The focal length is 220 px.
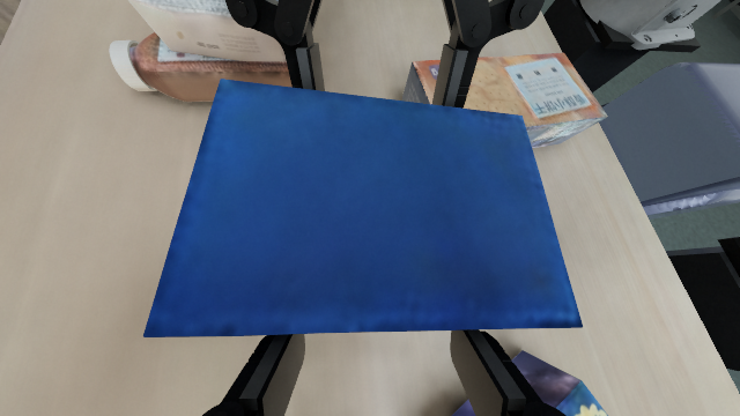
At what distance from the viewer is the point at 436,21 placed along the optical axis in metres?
0.33

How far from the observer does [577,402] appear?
0.480ft

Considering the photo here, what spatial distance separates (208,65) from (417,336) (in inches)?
12.24

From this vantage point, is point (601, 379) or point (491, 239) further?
point (601, 379)

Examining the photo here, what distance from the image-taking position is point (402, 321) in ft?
0.26

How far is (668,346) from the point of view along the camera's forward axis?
8.94 inches

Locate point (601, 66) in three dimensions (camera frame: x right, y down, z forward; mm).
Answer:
(456, -279, 434)

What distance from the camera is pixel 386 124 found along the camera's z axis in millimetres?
106

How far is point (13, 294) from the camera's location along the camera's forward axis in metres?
0.17

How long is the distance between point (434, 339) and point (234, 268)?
187 mm

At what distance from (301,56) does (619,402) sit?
14.85 inches

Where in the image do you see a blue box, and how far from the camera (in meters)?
[332,234], 0.086 meters

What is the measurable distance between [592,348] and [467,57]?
29.1cm

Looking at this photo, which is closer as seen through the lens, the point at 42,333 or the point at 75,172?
the point at 42,333

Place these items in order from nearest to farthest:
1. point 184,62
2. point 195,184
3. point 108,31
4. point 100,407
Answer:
point 195,184
point 100,407
point 184,62
point 108,31

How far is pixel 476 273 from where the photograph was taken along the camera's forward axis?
0.09 m

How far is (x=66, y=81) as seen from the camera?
225 mm

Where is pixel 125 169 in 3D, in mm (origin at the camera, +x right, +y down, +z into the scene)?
(-229, -36, 206)
